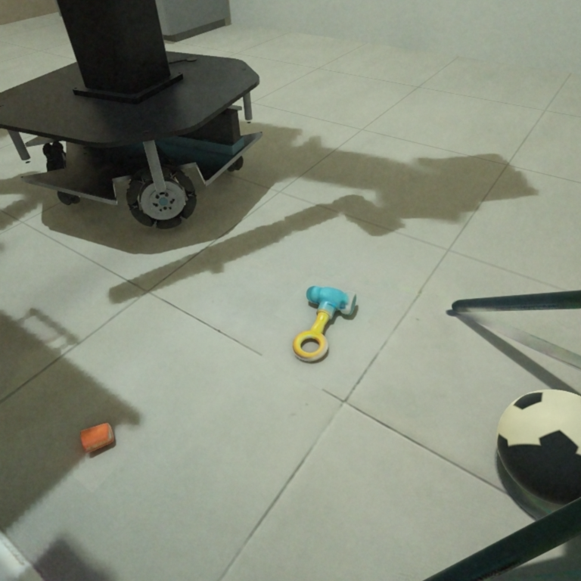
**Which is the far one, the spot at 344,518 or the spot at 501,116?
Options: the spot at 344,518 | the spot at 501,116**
the spot at 501,116

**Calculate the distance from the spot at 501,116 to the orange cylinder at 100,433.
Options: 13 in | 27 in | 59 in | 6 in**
59 in

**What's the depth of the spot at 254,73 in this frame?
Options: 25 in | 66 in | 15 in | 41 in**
41 in

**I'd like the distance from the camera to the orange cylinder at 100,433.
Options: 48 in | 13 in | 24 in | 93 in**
24 in

